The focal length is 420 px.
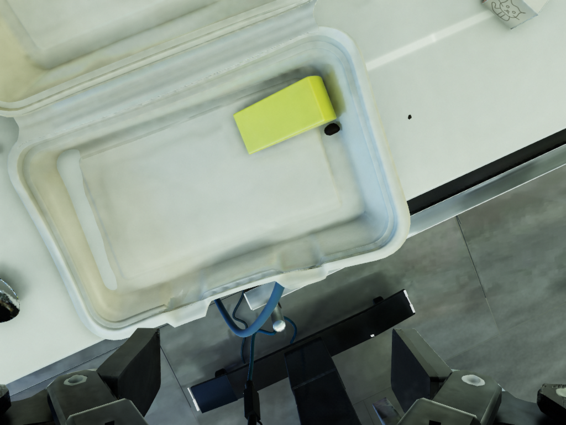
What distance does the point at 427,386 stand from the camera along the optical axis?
10.9cm

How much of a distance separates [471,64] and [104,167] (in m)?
0.28

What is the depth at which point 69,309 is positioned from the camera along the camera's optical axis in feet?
1.00

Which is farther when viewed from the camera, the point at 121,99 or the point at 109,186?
the point at 109,186

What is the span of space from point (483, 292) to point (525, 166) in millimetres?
1003

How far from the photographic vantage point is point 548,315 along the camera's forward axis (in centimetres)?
129.9

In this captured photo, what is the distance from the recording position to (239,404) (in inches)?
48.28

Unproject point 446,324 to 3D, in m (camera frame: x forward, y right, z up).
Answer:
(1.268, 0.490, -0.333)

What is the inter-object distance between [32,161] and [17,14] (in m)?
0.09

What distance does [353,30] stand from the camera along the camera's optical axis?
0.31m

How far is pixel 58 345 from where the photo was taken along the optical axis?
1.006 feet

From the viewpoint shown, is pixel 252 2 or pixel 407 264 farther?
pixel 407 264

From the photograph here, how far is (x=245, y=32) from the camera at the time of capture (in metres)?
0.24

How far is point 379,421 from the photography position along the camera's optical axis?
127.4 centimetres

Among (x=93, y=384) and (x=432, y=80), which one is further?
(x=432, y=80)

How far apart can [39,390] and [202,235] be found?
1.16 metres

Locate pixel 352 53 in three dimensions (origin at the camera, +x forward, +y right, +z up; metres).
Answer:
(0.236, 0.039, 0.088)
